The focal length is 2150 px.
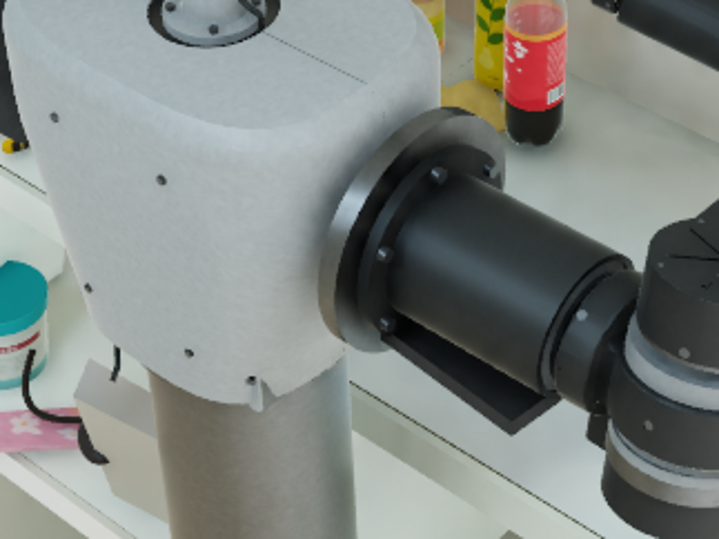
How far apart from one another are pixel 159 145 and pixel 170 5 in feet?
0.386

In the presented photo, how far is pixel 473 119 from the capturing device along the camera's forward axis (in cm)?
142.8

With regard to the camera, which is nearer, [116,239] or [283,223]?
[283,223]

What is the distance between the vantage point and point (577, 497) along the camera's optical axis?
5.945 feet

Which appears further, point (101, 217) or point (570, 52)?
point (570, 52)

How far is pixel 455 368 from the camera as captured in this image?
4.669 ft

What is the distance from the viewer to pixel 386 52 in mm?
1421

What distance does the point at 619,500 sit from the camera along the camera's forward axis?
1354 millimetres

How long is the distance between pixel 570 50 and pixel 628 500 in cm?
93.7

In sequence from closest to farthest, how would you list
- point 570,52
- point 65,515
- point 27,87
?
point 27,87 → point 570,52 → point 65,515

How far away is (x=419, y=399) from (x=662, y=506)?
0.581 m

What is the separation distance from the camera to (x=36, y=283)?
259.0 cm

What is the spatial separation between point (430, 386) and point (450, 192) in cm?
53.2

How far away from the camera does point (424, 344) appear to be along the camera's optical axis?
144.1cm

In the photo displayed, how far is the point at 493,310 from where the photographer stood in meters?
1.358

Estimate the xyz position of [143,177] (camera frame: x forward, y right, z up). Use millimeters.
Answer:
(1433, -144, 62)

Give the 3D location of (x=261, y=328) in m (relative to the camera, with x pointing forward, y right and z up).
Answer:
(1.487, -0.067, -0.041)
